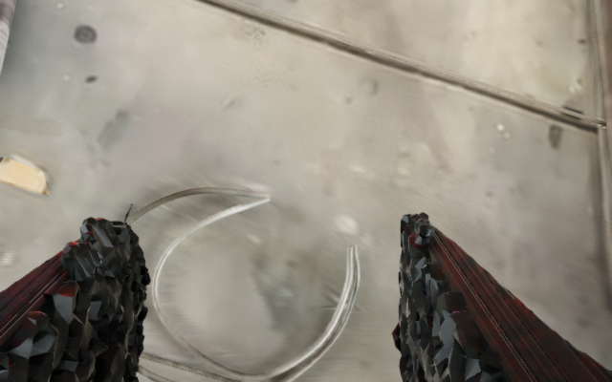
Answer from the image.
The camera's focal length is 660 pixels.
If I'm looking through this camera, how far away is the open metal ring at column 289, row 365? A rough figure will do. Answer: ~20cm
Which sits closer to the camera, the spot at column 221, row 366 or the spot at column 420, row 250, in this frame? Answer: the spot at column 420, row 250
What's the z-distance of the spot at column 410, row 247 from the camera? A rough figure will do. Answer: ~8cm
The spot at column 454, row 263 is how far from the camera? A rough figure will do. Answer: ~7cm
Given 33cm, is the spot at column 279, row 373 nearer the camera than that? Answer: yes
Depth reading at the spot at column 444, row 277? A rough figure will do. Answer: ~7cm
Distance of the open metal ring at column 289, row 365 relative to the spot at column 410, row 247? A rough figure will do. Answer: ~13cm
camera to the spot at column 450, row 332 distance pls
A rough figure will do. Answer: ~6cm
